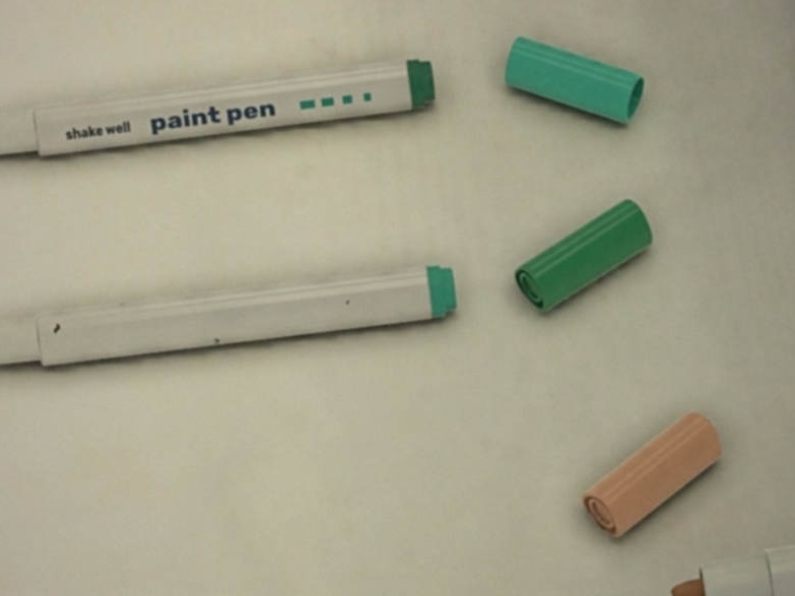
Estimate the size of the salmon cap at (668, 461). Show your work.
Real span ≈ 3.3 cm
Edges: (594, 520), (713, 426)
Span in the image = √((713 − 594)² + (520 − 426)²) = 152 px
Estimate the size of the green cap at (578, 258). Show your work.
Real span ≈ 3.3 cm
Edges: (523, 294), (645, 216)
Span in the image = √((645 − 523)² + (294 − 216)²) = 145 px
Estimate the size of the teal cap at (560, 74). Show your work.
Real span ≈ 3.3 cm
Edges: (507, 58), (639, 100)
Span in the image = √((639 − 507)² + (100 − 58)²) = 139 px
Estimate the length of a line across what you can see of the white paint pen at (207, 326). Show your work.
Real span ≈ 1.2 cm
Edges: (203, 293), (210, 345)
Span in the image = √((210 − 203)² + (345 − 293)²) = 52 px
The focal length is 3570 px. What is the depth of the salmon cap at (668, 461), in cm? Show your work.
Distance from the camera = focal length × real span / span in the image = 3570 × 3.3 / 152 = 77.5 cm
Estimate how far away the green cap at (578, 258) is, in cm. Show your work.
Distance from the camera = focal length × real span / span in the image = 3570 × 3.3 / 145 = 81.2 cm
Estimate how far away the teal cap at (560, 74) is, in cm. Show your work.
Distance from the camera = focal length × real span / span in the image = 3570 × 3.3 / 139 = 84.8 cm
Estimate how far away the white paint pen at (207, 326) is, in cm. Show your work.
Distance from the camera = focal length × real span / span in the image = 3570 × 1.2 / 52 = 82.4 cm
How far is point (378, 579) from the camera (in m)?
0.76
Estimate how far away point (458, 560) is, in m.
0.77
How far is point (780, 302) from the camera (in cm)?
80.3
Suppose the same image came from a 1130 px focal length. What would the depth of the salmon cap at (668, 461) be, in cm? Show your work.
Distance from the camera = focal length × real span / span in the image = 1130 × 3.3 / 152 = 24.5 cm
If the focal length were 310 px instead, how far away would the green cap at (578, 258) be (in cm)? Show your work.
Distance from the camera = focal length × real span / span in the image = 310 × 3.3 / 145 = 7.1 cm
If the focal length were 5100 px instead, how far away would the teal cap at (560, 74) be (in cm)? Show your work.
Distance from the camera = focal length × real span / span in the image = 5100 × 3.3 / 139 = 121.1 cm
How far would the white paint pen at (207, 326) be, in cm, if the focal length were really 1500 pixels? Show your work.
Distance from the camera = focal length × real span / span in the image = 1500 × 1.2 / 52 = 34.6 cm
